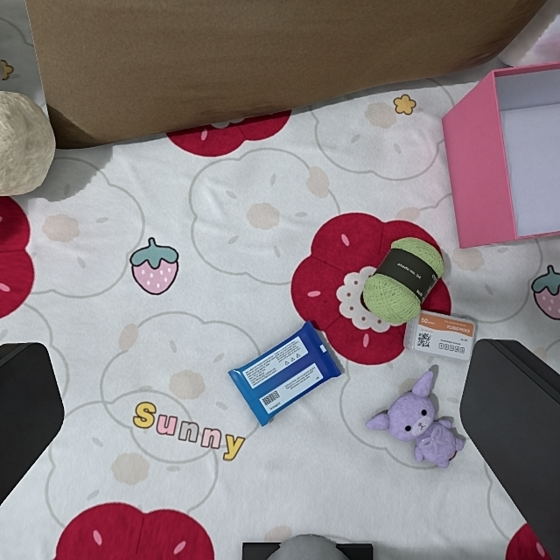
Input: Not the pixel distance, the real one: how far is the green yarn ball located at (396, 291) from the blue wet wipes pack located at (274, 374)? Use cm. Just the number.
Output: 19.1
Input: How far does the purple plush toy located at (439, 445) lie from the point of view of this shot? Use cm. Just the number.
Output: 43.3
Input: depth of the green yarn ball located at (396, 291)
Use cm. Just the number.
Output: 41.2
